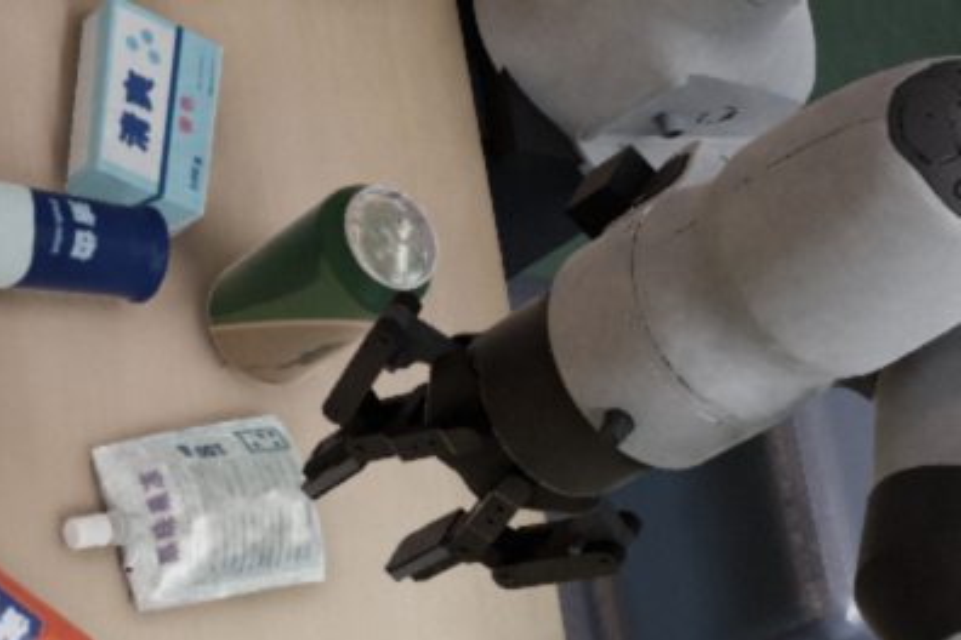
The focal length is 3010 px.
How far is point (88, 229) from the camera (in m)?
1.374
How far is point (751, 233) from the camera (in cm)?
97.5
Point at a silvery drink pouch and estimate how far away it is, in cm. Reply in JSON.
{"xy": [207, 532], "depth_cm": 138.2}
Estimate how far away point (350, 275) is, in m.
1.375
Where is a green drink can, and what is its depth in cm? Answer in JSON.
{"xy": [268, 326], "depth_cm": 141.8}
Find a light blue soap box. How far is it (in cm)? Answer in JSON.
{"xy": [127, 129], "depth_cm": 143.3}
